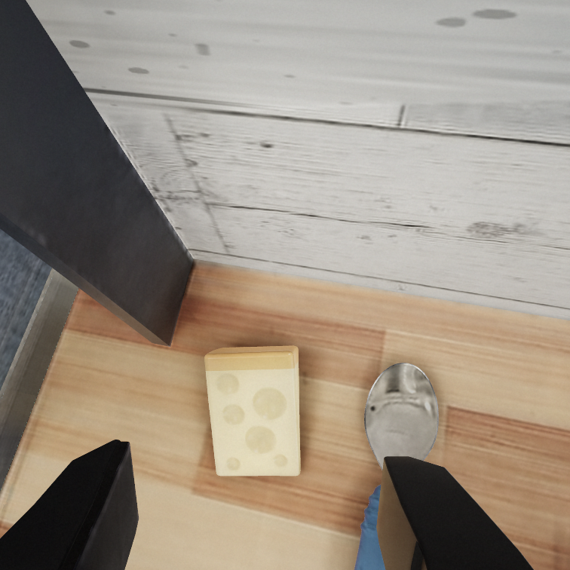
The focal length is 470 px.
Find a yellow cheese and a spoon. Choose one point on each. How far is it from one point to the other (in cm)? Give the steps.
Yellow cheese: pixel (251, 396), depth ≈ 19.1 cm
Spoon: pixel (415, 412), depth ≈ 20.2 cm
Offset across the image ≈ 7.1 cm
Depth offset = 20.2 − 19.1 = 1.1 cm
Straight-line distance = √(offset across the image² + depth offset²) = √(7.1² + 1.1²) = 7.2 cm
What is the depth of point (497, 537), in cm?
7.6
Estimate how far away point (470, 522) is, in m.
0.079
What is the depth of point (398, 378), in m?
0.205
